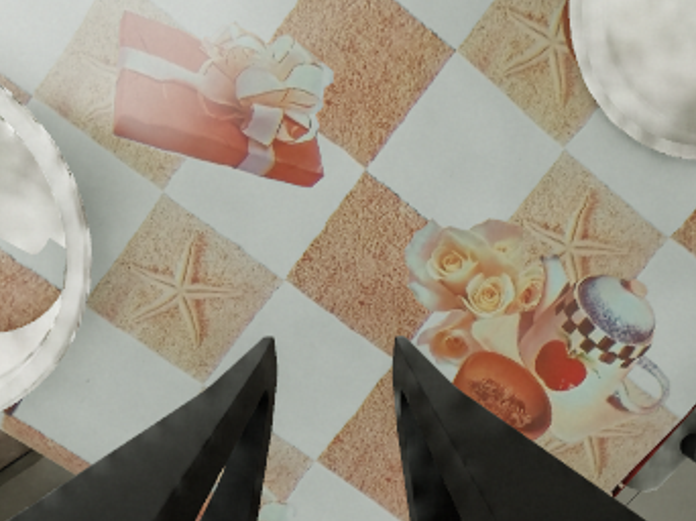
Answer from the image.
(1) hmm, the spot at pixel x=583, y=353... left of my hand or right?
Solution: right
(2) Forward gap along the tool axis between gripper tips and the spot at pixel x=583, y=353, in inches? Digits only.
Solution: 2.3
